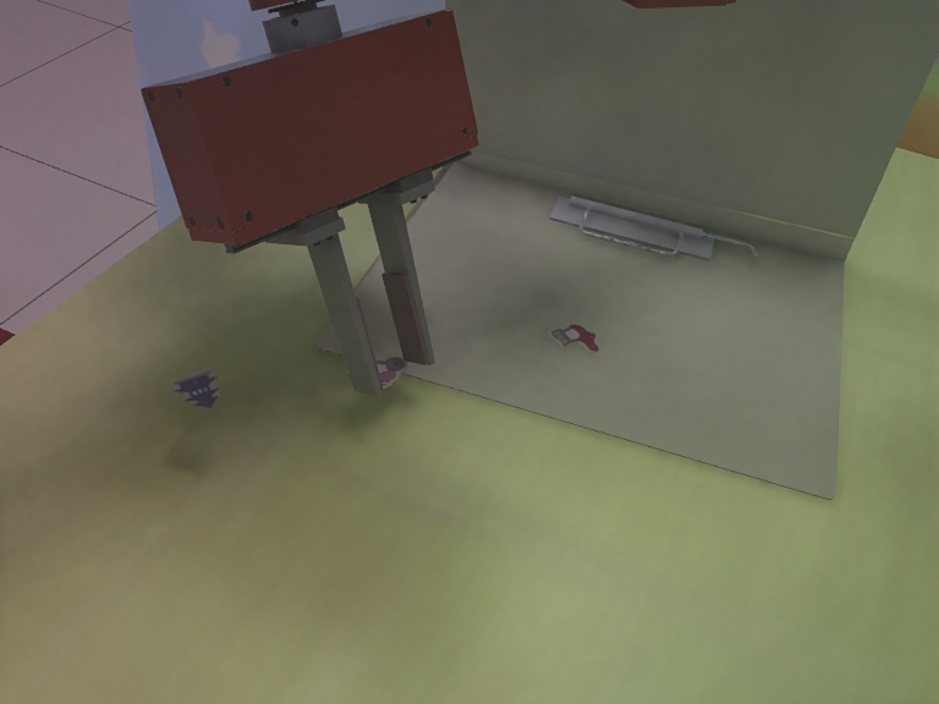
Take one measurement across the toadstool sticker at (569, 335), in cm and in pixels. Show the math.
Real size ≈ 3.0 cm
Opposite edges: (548, 332), (594, 340)
Apparent size = sqrt((594 - 548)^2 + (340 - 332)^2) = 47 px
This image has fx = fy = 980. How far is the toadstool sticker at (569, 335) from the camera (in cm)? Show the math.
Distance = focal length * real size / apparent size = 980 * 3.0 / 47 = 62.6 cm
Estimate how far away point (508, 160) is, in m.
0.768
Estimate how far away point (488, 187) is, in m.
0.761
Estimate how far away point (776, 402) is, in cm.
61.0
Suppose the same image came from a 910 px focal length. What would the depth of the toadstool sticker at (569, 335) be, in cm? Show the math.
Distance = focal length * real size / apparent size = 910 * 3.0 / 47 = 58.1 cm
